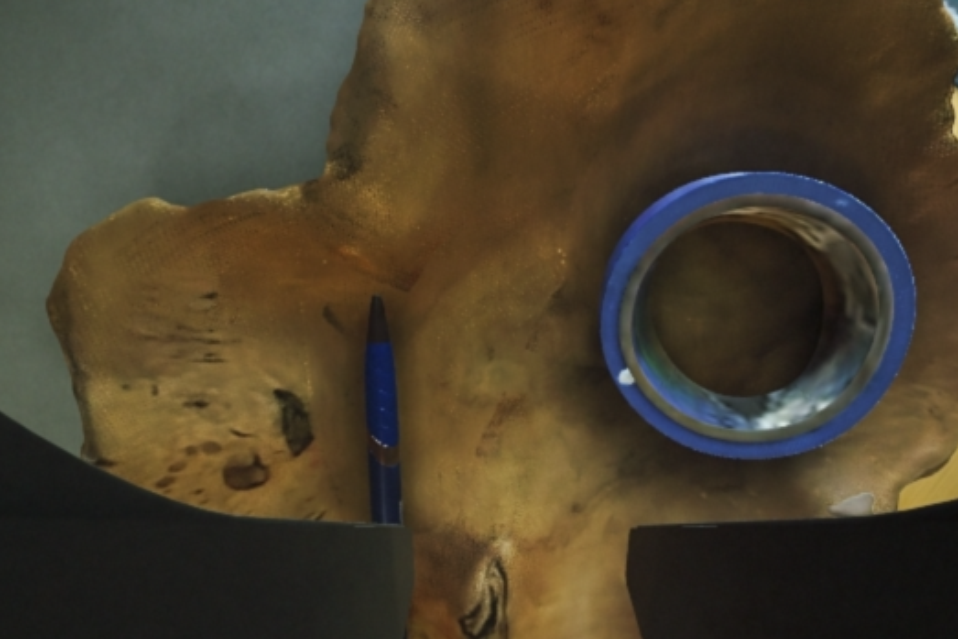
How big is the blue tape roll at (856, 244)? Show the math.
Actual size ≈ 9.5 cm
Edges: (757, 172), (757, 459)
Size in the image = 459 − 172 = 287 px
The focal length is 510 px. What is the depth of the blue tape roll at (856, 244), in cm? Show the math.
Distance from the camera = focal length × actual size ÷ size in the image = 510 × 9.5 ÷ 287 = 16.9 cm
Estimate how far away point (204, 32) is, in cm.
17.4
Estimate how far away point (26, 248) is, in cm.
18.4
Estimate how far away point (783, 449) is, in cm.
17.2
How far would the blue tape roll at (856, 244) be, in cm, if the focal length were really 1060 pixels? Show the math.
Distance from the camera = focal length × actual size ÷ size in the image = 1060 × 9.5 ÷ 287 = 35.1 cm
